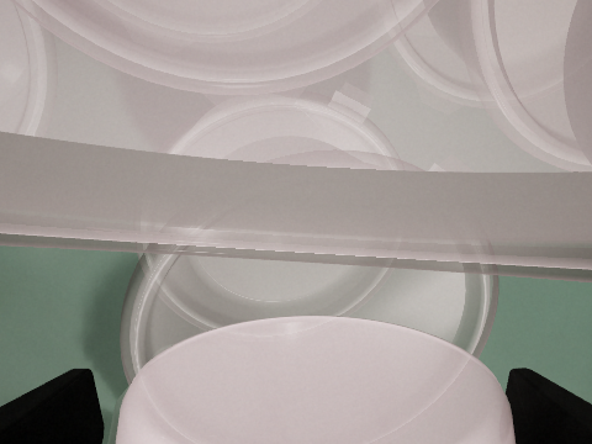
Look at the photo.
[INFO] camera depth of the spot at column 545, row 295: 22.3 cm
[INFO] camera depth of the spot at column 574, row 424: 6.2 cm
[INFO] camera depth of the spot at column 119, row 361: 19.8 cm
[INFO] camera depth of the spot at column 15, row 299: 17.8 cm
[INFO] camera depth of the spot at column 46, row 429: 7.0 cm
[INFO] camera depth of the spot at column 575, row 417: 6.3 cm
